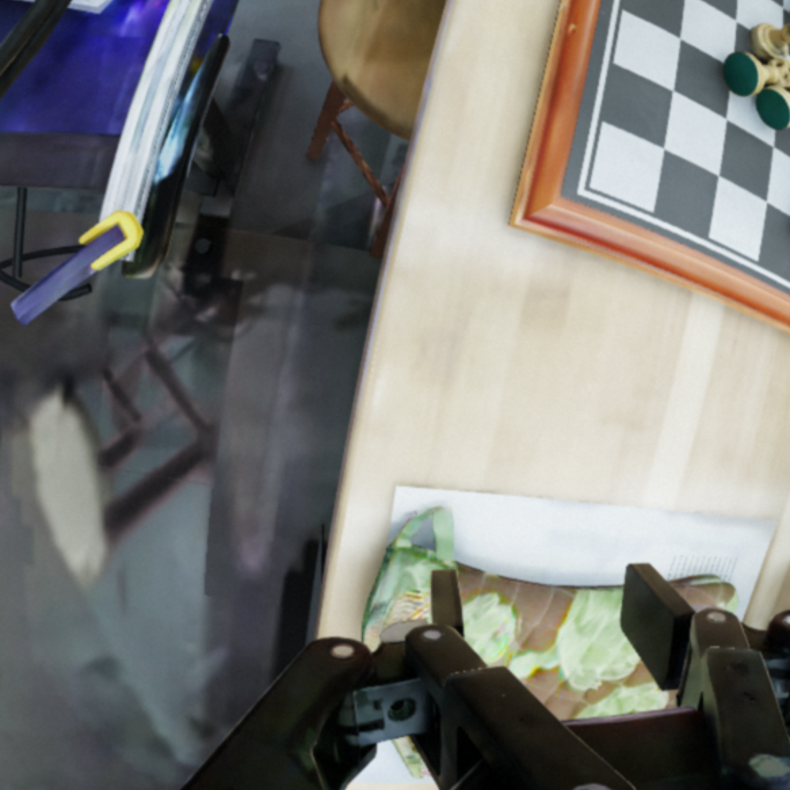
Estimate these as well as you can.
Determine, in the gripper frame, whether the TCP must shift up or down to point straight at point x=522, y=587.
Down
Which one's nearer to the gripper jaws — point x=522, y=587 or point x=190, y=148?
Point x=522, y=587
